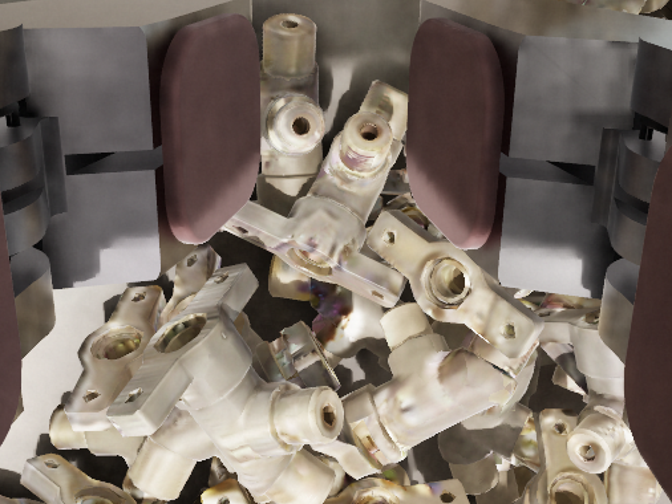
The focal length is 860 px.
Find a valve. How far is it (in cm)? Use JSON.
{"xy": [209, 362], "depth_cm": 13.6}
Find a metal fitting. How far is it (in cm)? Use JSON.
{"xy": [331, 252], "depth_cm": 15.8}
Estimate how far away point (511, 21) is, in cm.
11.3
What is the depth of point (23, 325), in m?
0.096
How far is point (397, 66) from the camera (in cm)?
19.1
